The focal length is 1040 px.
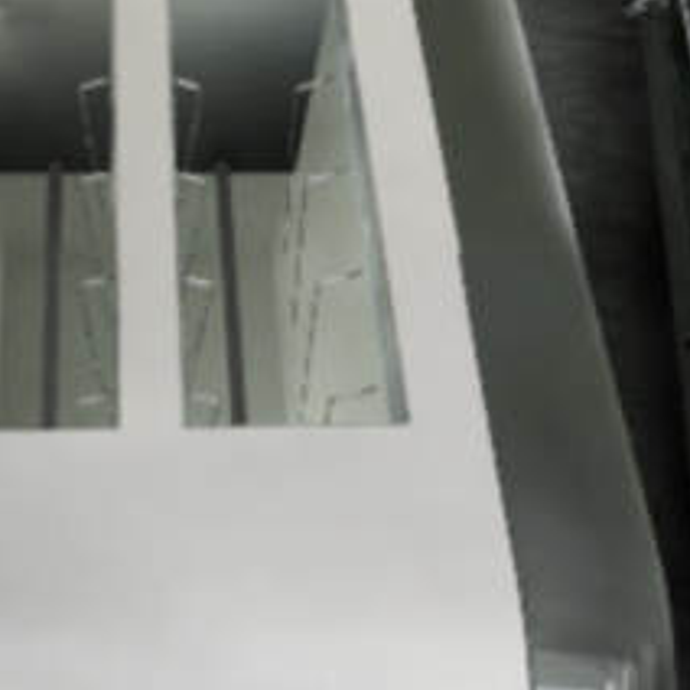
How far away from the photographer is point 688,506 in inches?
15.35

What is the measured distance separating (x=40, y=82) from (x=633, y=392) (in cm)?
25.3

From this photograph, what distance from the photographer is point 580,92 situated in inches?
19.20

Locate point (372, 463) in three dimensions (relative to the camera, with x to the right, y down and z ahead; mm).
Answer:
(4, 19, 167)

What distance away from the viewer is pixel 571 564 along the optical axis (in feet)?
0.536

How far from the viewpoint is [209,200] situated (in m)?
0.335

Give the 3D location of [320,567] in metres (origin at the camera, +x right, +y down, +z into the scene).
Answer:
(-0.004, 0.034, 0.156)

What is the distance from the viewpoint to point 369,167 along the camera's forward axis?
0.199m

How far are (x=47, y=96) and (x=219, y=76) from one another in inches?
1.78

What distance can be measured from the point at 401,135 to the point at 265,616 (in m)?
0.098

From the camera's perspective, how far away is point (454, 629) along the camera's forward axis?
6.14 inches

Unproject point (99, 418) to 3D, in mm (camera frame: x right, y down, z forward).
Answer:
(-78, 23, 322)

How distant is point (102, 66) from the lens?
261mm

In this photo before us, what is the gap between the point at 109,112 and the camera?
0.275m

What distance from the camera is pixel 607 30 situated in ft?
1.676
